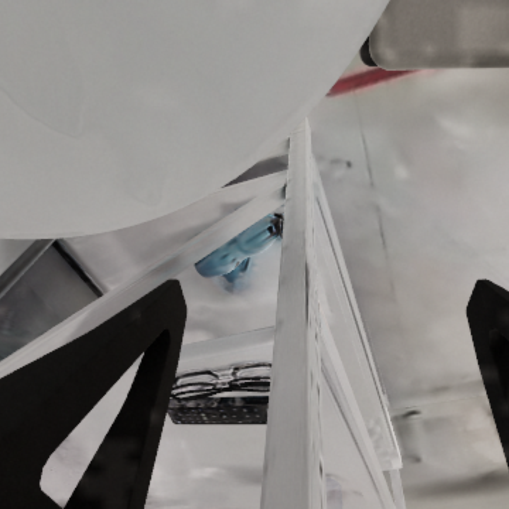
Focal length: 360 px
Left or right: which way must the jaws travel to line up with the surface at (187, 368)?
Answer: left
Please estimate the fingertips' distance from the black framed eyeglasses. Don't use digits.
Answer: three hundred thirty-six millimetres
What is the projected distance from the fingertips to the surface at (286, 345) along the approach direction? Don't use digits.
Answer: one hundred eighteen millimetres
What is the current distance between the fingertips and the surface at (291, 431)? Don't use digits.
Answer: one hundred seventy-nine millimetres
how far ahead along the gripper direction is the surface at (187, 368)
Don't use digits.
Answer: one hundred sixty-six millimetres
